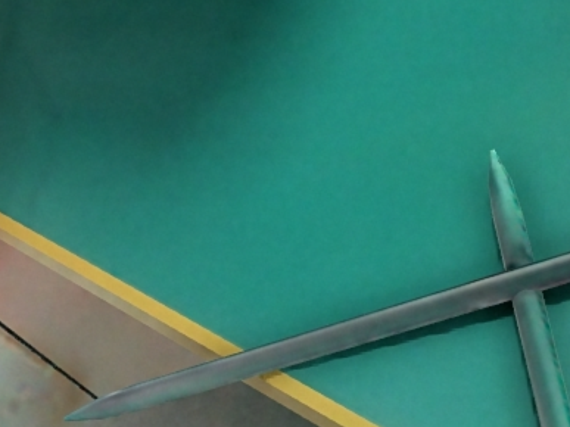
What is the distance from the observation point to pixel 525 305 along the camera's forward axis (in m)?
0.24

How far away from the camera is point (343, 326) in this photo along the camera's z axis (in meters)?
0.25

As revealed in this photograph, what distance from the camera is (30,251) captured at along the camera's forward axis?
0.990 feet

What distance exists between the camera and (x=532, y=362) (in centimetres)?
23.1

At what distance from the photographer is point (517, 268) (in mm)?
239

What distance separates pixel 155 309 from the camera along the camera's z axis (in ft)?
0.89
